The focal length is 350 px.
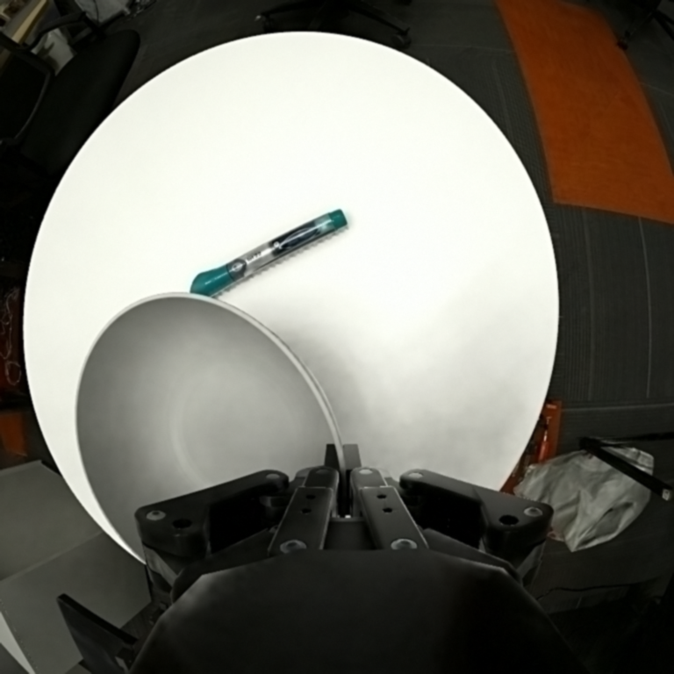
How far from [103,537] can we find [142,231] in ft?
3.984

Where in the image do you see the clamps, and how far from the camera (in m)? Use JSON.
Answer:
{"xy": [531, 448], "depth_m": 0.848}

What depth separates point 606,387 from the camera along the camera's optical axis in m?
0.828

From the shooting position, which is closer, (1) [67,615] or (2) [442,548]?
(2) [442,548]

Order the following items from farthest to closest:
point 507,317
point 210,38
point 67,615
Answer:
point 210,38, point 67,615, point 507,317

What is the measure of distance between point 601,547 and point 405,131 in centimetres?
135.1

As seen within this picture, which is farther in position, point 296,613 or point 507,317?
point 507,317

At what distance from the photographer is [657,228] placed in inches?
31.12

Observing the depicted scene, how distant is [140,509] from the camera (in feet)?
0.275

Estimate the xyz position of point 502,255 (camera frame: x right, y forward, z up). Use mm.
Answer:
(120, 227, 59)

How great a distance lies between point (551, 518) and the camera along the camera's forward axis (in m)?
0.079

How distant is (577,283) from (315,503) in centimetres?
107.8

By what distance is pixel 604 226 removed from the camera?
83.9 centimetres

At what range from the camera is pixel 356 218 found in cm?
24.9

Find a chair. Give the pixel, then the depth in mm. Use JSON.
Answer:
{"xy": [330, 9], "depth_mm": 879}

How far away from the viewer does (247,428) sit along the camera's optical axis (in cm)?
21.0

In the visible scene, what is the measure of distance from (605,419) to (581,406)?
11.1cm

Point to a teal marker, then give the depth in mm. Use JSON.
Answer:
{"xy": [274, 248], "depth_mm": 244}

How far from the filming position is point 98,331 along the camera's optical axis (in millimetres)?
299

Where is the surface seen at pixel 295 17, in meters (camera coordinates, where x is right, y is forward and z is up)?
(-0.187, 1.082, 1.438)
